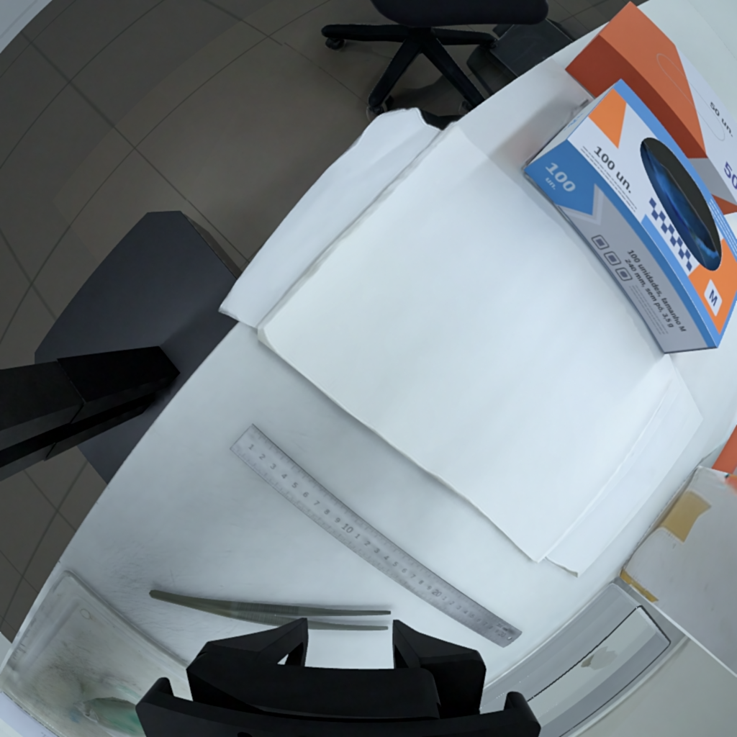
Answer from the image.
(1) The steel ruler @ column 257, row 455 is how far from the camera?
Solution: 24.4 cm from the camera.
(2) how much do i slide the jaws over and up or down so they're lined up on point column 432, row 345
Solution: Approximately 5.0 cm right and 15.1 cm up.
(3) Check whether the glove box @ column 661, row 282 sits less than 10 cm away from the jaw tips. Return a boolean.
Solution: false
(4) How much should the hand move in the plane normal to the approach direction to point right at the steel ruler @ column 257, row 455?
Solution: Move 6.6 cm left and 7.8 cm up.
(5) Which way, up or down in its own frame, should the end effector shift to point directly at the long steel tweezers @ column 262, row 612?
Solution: The gripper should go down.
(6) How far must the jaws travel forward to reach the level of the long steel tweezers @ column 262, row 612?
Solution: It's 10.2 cm.
